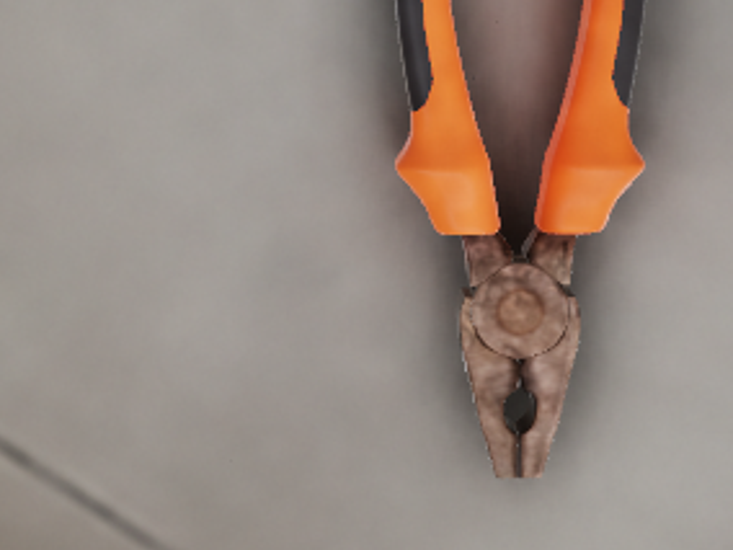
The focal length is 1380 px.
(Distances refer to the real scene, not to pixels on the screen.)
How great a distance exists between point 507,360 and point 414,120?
0.053 metres

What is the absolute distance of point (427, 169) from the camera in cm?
27.4

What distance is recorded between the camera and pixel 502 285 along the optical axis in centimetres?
28.4

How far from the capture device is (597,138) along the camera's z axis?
27.5cm

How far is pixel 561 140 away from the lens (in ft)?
0.912

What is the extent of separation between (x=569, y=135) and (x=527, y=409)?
0.061 meters

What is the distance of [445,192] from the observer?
276 millimetres

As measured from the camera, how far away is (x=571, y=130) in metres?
0.276

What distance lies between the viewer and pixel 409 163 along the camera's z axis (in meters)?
0.276

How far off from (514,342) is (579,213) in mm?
30

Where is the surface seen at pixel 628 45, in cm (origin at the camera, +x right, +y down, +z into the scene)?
(5.2, -4.5, 27.2)

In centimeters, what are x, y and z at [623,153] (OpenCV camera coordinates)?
(5.1, -2.4, 27.5)

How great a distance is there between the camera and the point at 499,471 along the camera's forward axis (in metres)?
0.292

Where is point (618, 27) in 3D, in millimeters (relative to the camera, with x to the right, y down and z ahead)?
(50, -49, 272)

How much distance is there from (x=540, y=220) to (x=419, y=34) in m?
0.045

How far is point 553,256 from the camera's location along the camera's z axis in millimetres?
283

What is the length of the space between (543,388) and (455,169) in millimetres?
50
